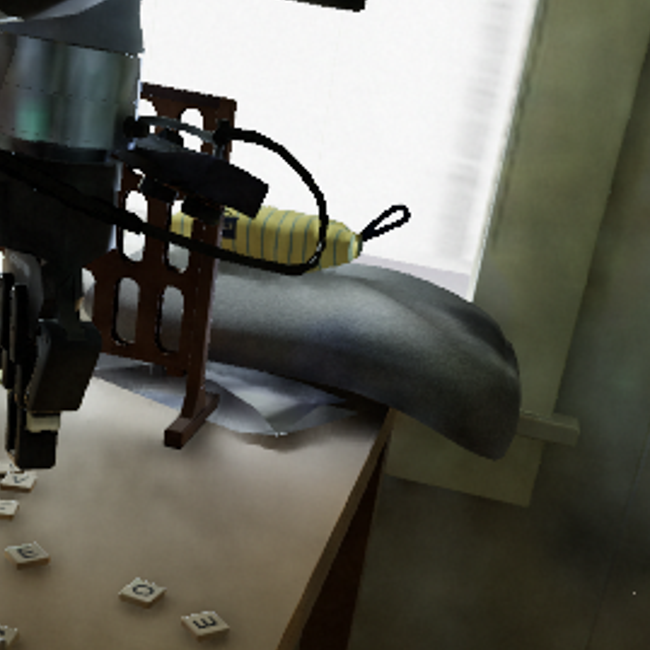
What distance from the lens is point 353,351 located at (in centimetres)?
83.8

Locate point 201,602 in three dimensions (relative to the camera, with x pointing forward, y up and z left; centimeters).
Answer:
(53.6, -15.2, 6.7)

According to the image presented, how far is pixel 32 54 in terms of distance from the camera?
0.491 m

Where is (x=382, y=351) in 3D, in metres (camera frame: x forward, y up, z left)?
(0.838, -0.024, -0.049)

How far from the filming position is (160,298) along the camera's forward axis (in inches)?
30.39

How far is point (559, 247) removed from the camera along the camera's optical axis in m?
1.056

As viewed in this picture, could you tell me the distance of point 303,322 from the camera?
0.854 m

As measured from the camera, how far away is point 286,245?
2.991 feet

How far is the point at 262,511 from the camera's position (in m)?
0.660

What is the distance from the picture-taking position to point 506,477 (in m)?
1.121

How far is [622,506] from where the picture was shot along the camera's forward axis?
1125mm

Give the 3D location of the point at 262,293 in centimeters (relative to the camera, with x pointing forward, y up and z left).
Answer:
(88.5, 2.4, 5.4)
